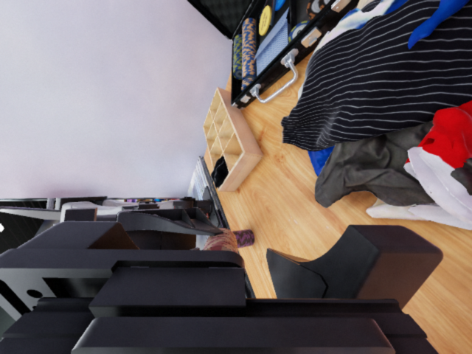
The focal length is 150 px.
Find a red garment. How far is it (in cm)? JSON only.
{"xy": [435, 175], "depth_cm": 10.8}
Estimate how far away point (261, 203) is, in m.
0.344
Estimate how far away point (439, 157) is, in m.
0.104
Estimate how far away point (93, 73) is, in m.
0.463
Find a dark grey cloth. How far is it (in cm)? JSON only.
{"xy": [384, 160], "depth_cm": 13.4}
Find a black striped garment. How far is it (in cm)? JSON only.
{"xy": [356, 78], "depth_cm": 13.4}
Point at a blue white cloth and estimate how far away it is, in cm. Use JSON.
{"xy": [354, 21], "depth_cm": 13.8}
